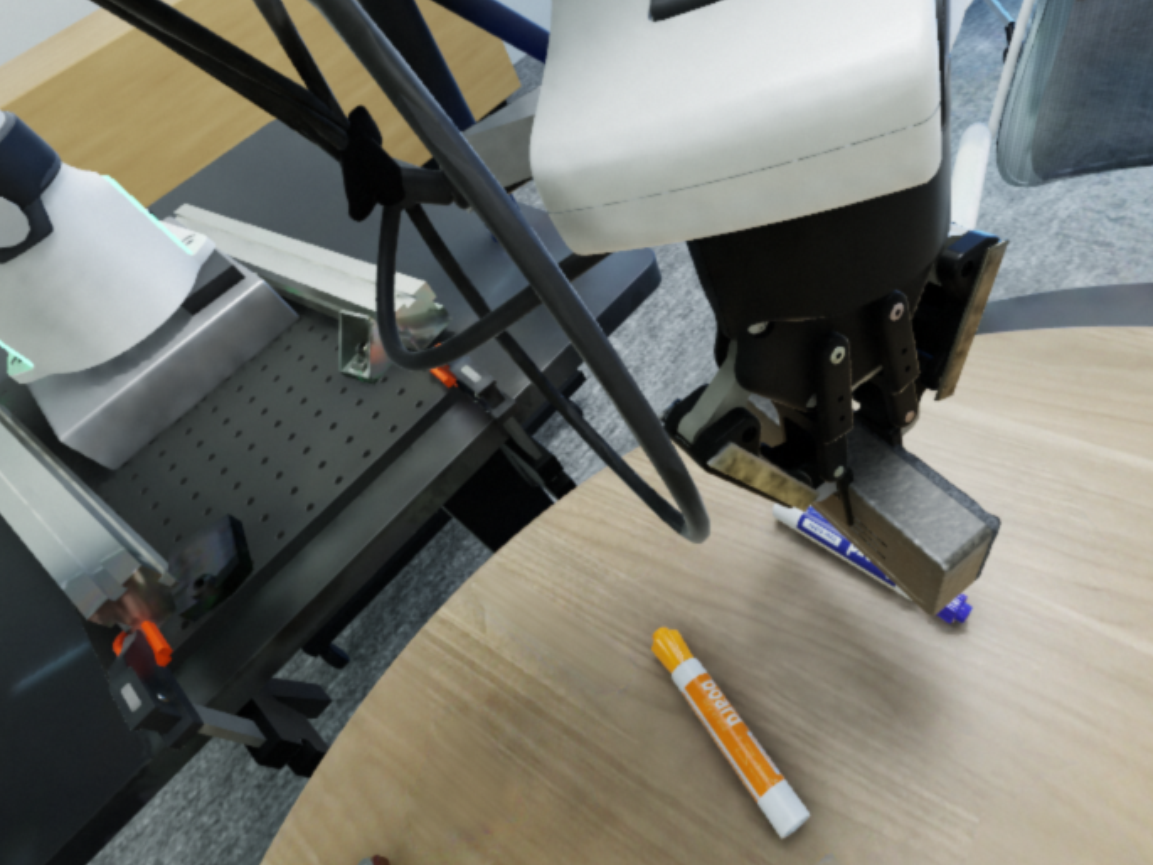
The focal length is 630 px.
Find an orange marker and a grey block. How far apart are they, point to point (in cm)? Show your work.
Orange marker: pixel (786, 817), depth ≈ 29.3 cm
Grey block: pixel (941, 542), depth ≈ 23.1 cm
Offset across the image ≈ 14.2 cm
Depth offset = 29.3 − 23.1 = 6.2 cm
Straight-line distance = √(offset across the image² + depth offset²) = √(14.2² + 6.2²) = 15.5 cm
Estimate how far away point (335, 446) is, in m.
0.472
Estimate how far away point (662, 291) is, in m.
1.646
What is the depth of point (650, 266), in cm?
51.8
